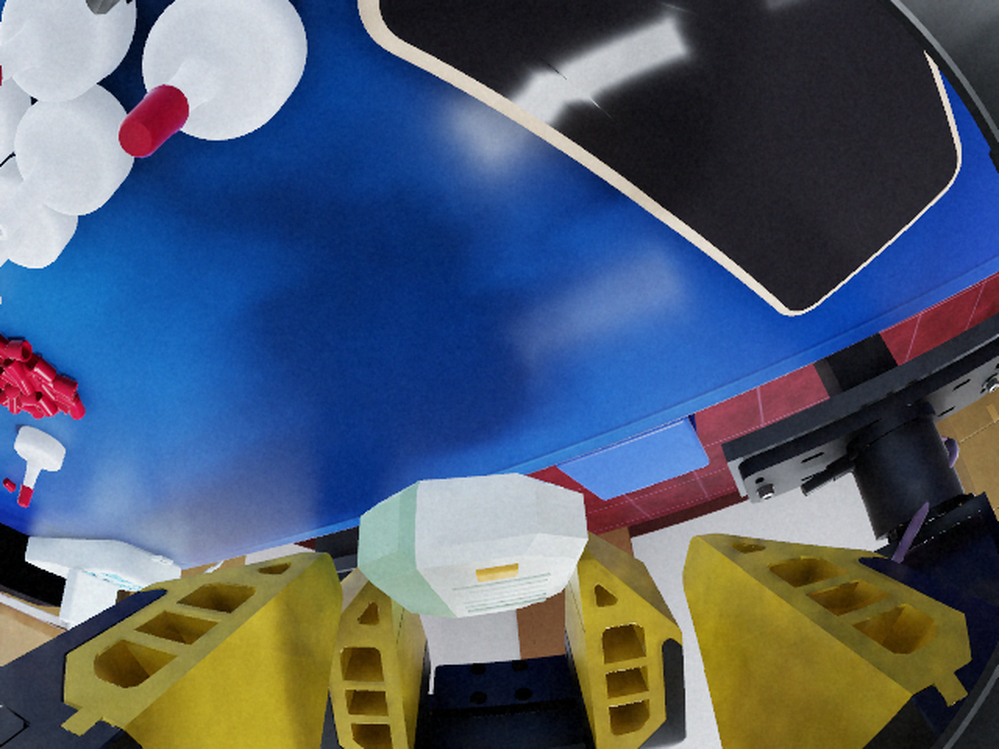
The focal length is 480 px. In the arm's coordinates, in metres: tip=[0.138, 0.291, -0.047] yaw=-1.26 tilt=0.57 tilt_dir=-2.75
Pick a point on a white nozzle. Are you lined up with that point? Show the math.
White nozzle: pixel (75, 169)
Where the gripper would land: (504, 500)
Offset right in the image ≈ -0.087 m
Offset up in the image ≈ 0.072 m
Image right, in the arm's axes = (cos(yaw), sin(yaw)) = (cos(-1.26), sin(-1.26)) = (0.306, -0.952)
Image up, in the arm's axes = (-sin(yaw), cos(yaw)) = (0.952, 0.306)
Move = offset right × image right + offset up × image up = -0.087 × (0.306, -0.952) + 0.072 × (0.952, 0.306) = (0.042, 0.105) m
Target = tip + move = (0.138, 0.291) + (0.042, 0.105) = (0.180, 0.396) m
Distance to move = √(0.042² + 0.105²) = 0.113 m
Lined up (within 0.02 m)? 0.113 ≥ 0.02, so no
